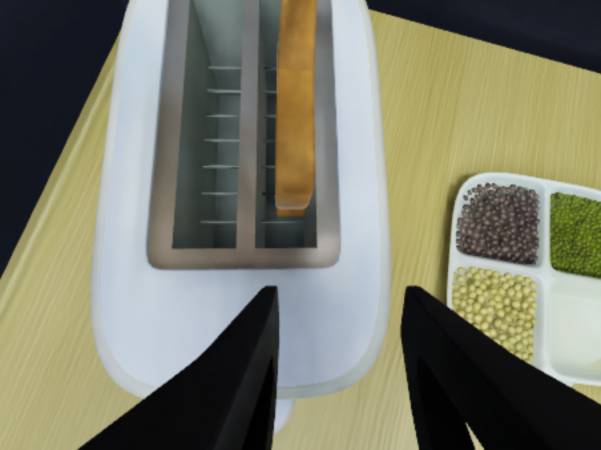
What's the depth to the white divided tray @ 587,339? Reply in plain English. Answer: The white divided tray @ 587,339 sits 0.333m from the camera.
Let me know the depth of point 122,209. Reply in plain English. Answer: From the look of it, point 122,209 is 0.180m from the camera.
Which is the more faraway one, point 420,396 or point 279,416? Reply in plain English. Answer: As for point 420,396 and point 279,416, the farther away is point 279,416.
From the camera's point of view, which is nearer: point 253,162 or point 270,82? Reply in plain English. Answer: Of the two, point 253,162 and point 270,82, the one nearest the camera is point 253,162.
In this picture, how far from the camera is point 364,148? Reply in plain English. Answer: The camera sees point 364,148 at a depth of 0.191m.
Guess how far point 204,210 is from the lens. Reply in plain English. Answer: Relative to the camera, point 204,210 sits at a depth of 0.253m.
